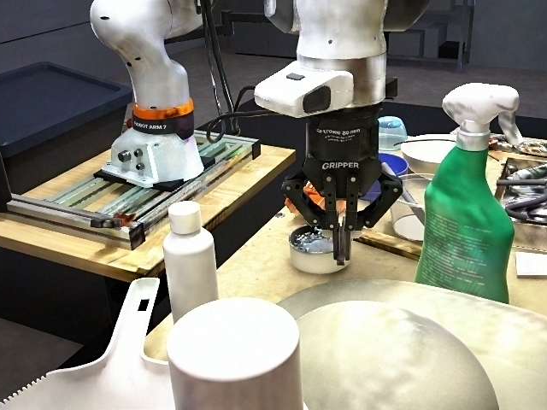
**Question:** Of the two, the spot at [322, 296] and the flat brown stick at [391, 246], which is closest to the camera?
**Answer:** Closer: the spot at [322, 296]

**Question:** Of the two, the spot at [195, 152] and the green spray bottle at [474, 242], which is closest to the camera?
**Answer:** Closer: the green spray bottle at [474, 242]

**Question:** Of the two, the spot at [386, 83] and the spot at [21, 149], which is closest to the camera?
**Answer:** Closer: the spot at [386, 83]

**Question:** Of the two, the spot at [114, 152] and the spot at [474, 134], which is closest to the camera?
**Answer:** Closer: the spot at [474, 134]

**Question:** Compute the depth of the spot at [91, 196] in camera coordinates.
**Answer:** Roughly 1.319 m from the viewpoint.

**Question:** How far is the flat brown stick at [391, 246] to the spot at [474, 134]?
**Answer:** Looks like 0.254 m.

